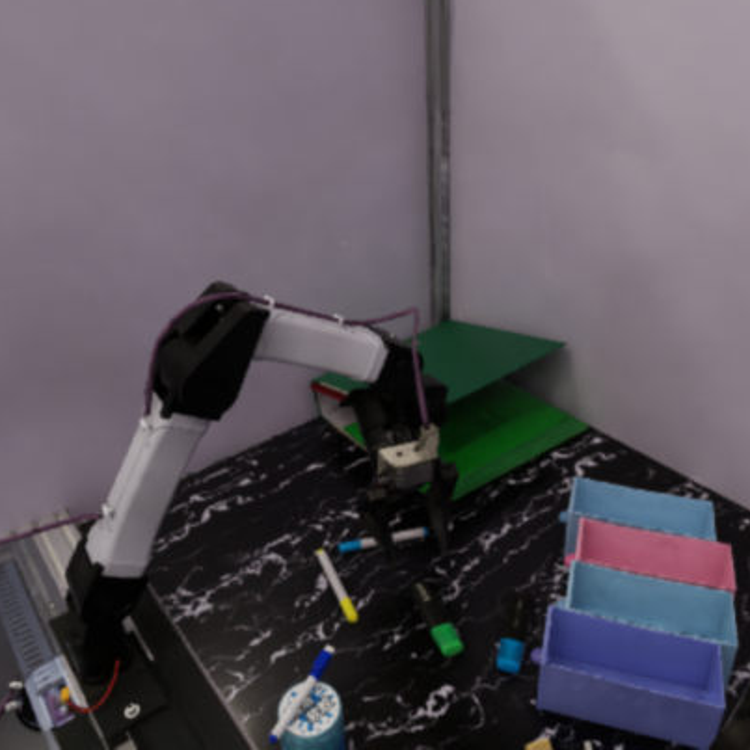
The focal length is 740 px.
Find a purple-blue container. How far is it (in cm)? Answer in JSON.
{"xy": [646, 678], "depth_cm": 80.1}
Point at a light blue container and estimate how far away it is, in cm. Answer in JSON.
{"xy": [657, 607], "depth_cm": 84.5}
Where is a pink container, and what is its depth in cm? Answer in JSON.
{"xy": [609, 548], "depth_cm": 92.2}
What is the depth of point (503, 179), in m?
1.194
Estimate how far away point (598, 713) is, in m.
0.752
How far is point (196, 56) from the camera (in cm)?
98.4
